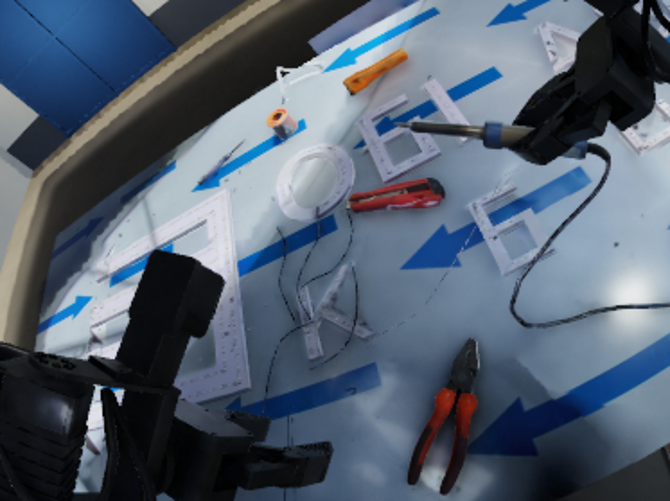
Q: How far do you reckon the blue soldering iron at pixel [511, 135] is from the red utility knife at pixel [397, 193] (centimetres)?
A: 19.9 cm
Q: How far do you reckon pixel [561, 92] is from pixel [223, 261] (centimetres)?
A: 53.8 cm
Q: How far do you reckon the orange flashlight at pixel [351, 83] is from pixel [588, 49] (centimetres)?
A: 47.2 cm
